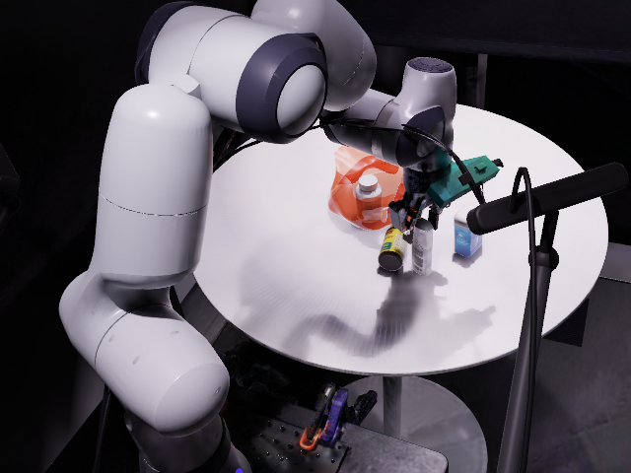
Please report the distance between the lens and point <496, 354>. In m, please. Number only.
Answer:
1.15
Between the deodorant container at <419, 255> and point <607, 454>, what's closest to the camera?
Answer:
deodorant container at <419, 255>
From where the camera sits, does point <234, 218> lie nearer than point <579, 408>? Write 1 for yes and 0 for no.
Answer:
1
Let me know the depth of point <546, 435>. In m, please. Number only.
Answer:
2.16
